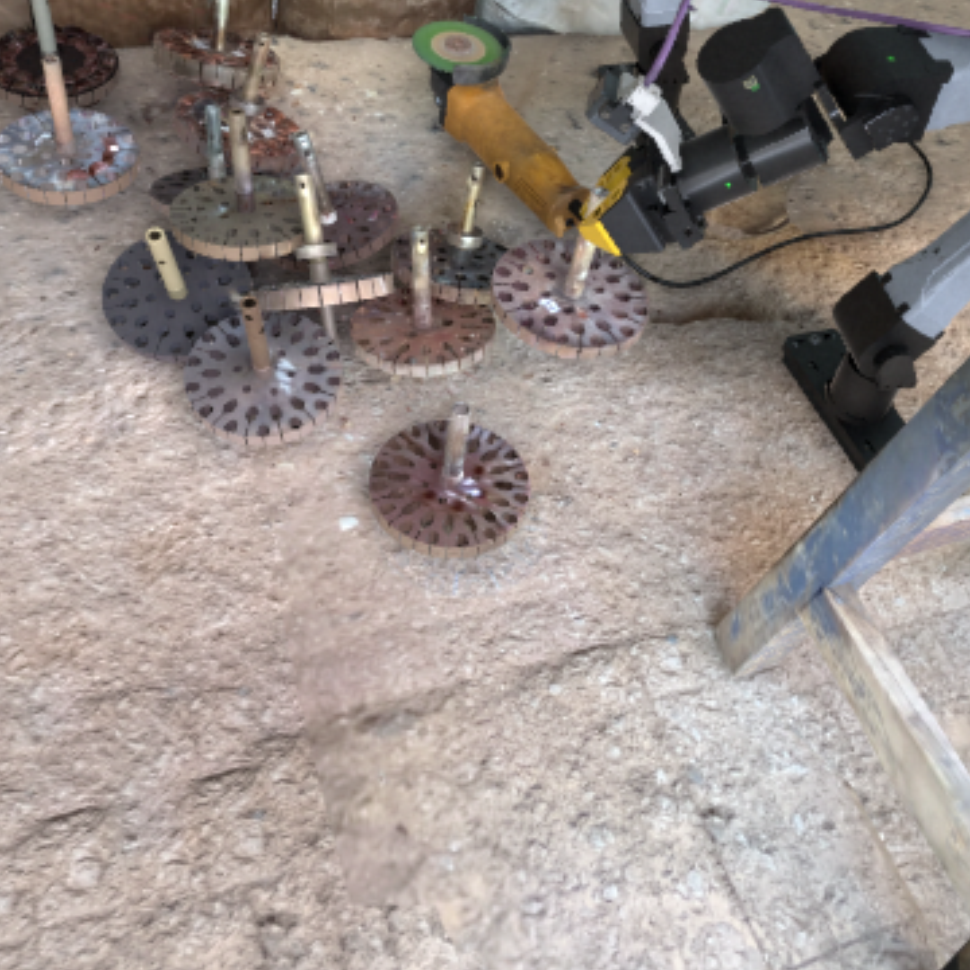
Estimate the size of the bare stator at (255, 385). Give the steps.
True size ≈ 14.2 cm
Edge pixels: (210, 431), (317, 323)
Size in the image = √((317 - 210)² + (431 - 323)²) = 152 px
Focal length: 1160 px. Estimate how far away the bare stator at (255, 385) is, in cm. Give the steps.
Depth = focal length · true size / size in the image = 1160 · 14.2 / 152 = 108.4 cm
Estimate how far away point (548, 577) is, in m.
0.995
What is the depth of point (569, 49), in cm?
154.9
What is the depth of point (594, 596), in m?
0.992
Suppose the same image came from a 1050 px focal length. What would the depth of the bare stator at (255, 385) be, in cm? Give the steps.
Depth = focal length · true size / size in the image = 1050 · 14.2 / 152 = 98.1 cm
